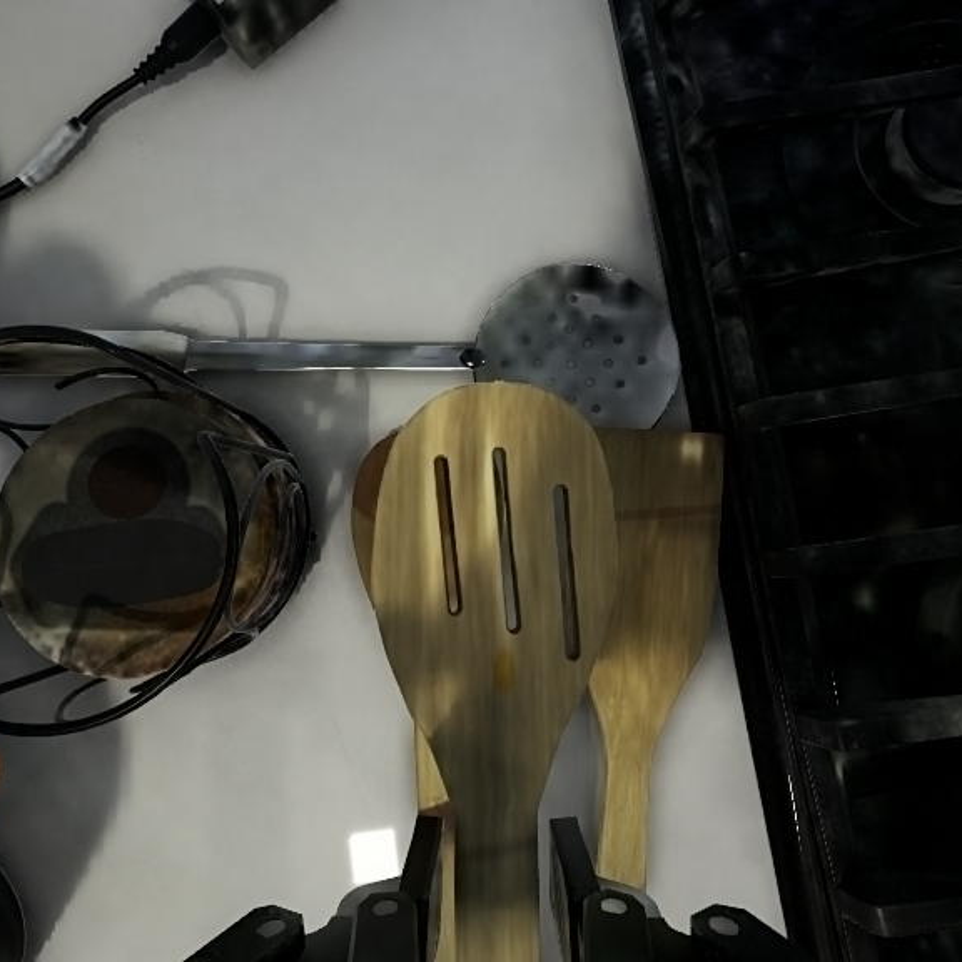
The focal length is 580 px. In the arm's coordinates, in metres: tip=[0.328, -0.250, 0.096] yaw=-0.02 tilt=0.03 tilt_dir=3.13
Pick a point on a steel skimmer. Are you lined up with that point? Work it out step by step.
Steel skimmer: pixel (503, 343)
Where the gripper would land: (500, 742)
Error right in the picture ≈ 0.002 m
Error up in the picture ≈ 0.165 m
Picture right, in the arm's axes = (cos(yaw), sin(yaw)) = (cos(-0.02), sin(-0.02)) = (1.000, -0.020)
Picture up, in the arm's axes = (-sin(yaw), cos(yaw)) = (0.020, 1.000)
Move = error right × picture right + error up × picture up = 0.002 × (1.000, -0.020) + 0.165 × (0.020, 1.000) = (0.005, 0.165) m
Goal = tip + move = (0.328, -0.250) + (0.005, 0.165) = (0.333, -0.085) m
Length of the move = √(0.005² + 0.165²) = 0.165 m
Lined up (within 0.02 m)? 0.165 ≥ 0.02, so no
